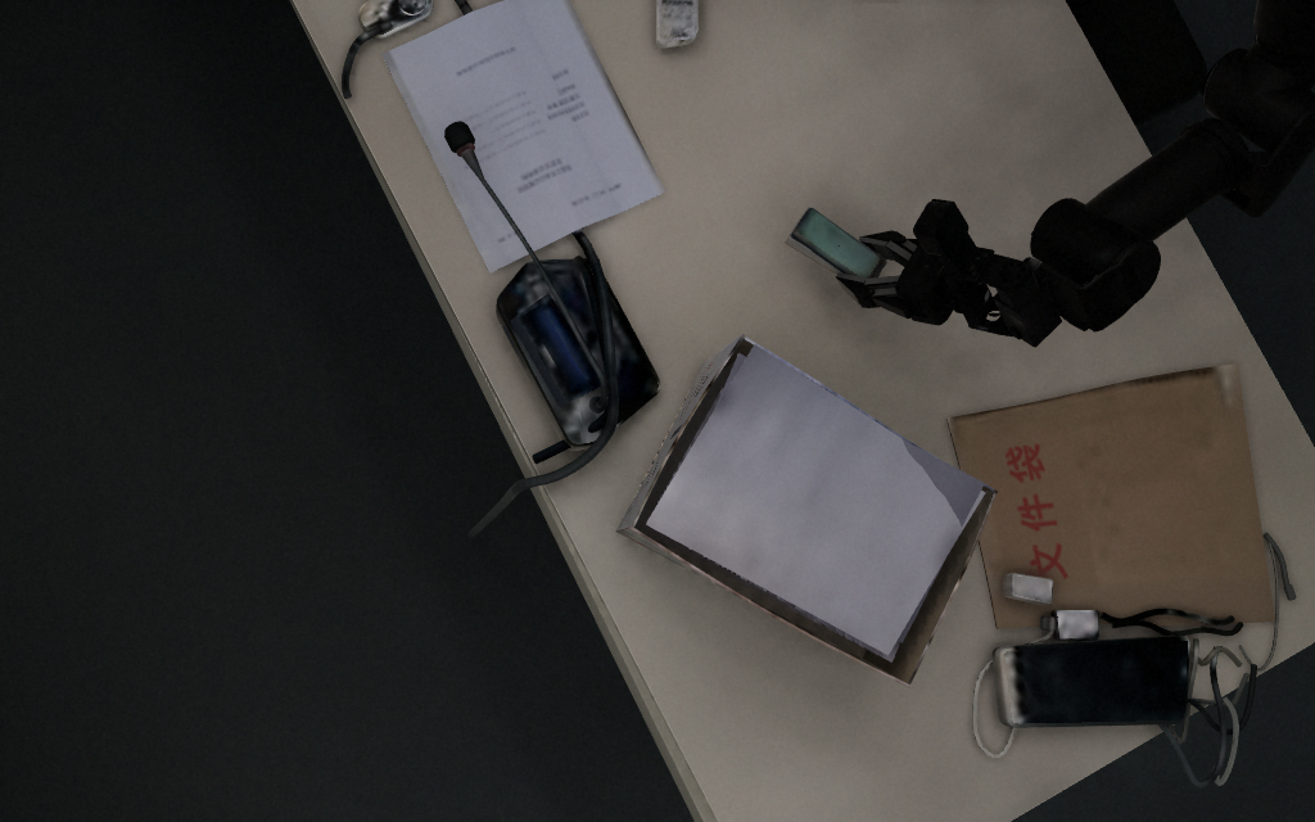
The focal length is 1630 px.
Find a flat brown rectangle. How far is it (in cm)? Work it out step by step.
Position in the image: (1128, 475)
Edges: (1092, 389), (1125, 617)
Span in pixels = sqrt((1125 - 1092)^2 + (617 - 389)^2) = 230 px
Actual span ≈ 27.2 cm
Distance from the camera = focal length * actual span / span in pixels = 1630 * 27.2 / 230 = 192.8 cm
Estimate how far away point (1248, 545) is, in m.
1.951
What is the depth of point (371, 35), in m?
1.877
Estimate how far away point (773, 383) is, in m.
1.675
